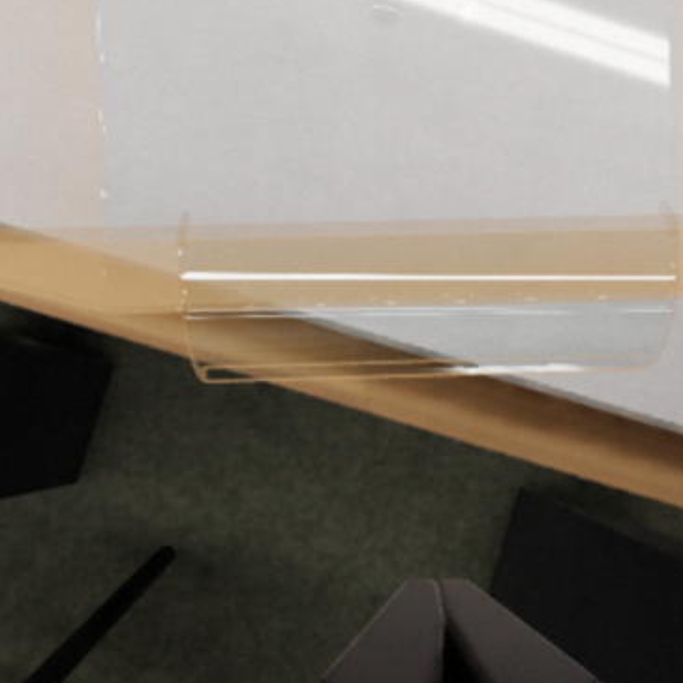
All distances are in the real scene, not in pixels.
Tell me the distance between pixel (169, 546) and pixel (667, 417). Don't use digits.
Seventy-six centimetres
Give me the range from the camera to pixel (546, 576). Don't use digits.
Sixty-five centimetres
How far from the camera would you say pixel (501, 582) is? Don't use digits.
Eighty centimetres
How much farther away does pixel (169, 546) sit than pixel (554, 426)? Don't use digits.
Sixty-six centimetres
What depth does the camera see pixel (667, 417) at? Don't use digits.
Nineteen centimetres
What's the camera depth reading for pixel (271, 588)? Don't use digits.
Eighty-six centimetres
